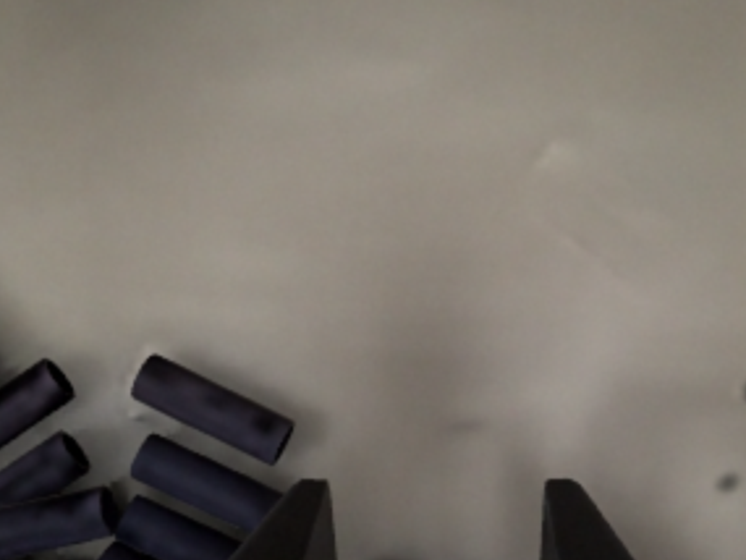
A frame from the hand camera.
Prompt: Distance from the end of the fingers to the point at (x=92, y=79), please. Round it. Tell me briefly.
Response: About 9 cm.

